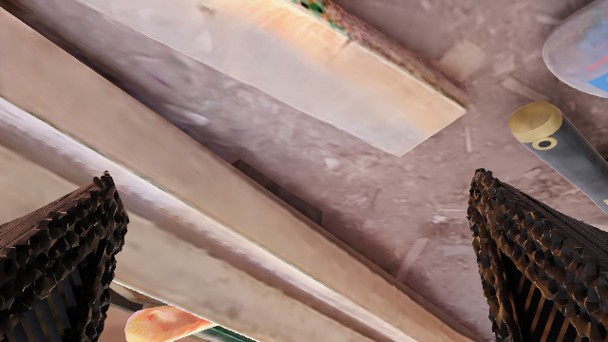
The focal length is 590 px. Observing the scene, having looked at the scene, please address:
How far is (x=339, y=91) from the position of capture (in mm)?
342

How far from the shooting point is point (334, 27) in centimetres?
30.4

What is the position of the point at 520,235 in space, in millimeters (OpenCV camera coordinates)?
(45, 13, 123)

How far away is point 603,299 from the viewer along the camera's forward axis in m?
0.090

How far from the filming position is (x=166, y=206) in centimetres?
36.9

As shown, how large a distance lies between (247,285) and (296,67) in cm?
17.3

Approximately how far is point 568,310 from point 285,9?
22.2 cm

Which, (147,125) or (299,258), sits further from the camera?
(299,258)

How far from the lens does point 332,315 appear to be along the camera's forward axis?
48.8cm

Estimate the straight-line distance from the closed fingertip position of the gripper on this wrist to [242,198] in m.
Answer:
0.252

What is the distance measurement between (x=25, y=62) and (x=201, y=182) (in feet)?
0.414

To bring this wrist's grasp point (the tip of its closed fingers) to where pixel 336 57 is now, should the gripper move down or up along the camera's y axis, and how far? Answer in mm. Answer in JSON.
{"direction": "up", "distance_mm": 68}

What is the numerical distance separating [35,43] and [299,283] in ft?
0.834

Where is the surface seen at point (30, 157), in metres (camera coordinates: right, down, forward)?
(-0.145, -0.007, 0.312)

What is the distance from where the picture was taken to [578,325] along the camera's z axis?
0.098 metres

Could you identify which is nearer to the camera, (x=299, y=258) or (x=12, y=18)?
(x=12, y=18)

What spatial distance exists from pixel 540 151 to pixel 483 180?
0.261 metres

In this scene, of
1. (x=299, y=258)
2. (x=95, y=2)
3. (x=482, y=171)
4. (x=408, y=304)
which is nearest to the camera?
(x=482, y=171)

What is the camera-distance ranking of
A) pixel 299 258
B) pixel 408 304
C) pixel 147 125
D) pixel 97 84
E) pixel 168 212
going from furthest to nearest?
1. pixel 408 304
2. pixel 299 258
3. pixel 168 212
4. pixel 147 125
5. pixel 97 84

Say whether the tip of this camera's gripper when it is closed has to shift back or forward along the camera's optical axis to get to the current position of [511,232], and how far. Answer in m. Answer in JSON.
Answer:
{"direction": "back", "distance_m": 0.028}

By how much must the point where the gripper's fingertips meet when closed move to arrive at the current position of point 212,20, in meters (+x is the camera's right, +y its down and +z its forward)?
(-0.044, -0.082, 0.139)

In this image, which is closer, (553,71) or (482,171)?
(482,171)

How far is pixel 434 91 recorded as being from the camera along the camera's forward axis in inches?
13.57

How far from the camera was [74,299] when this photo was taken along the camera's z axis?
0.133 metres

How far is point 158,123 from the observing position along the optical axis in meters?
0.359

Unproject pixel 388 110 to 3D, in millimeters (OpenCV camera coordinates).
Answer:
(51, -37, 357)
